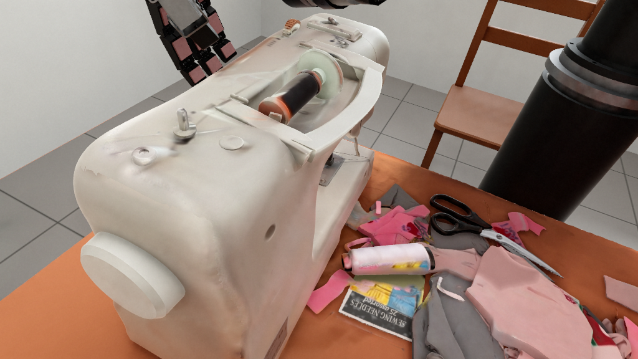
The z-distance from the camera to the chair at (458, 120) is 147.8 cm.
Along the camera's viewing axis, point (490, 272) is 49.5 cm out.
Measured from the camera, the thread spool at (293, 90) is 26.8 cm away.
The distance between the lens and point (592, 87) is 51.6 cm.
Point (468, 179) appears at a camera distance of 192.7 cm.
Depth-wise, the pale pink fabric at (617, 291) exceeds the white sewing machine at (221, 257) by 31.2 cm.
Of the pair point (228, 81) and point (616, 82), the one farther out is point (616, 82).
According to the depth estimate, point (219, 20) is 59.4 cm from the camera.
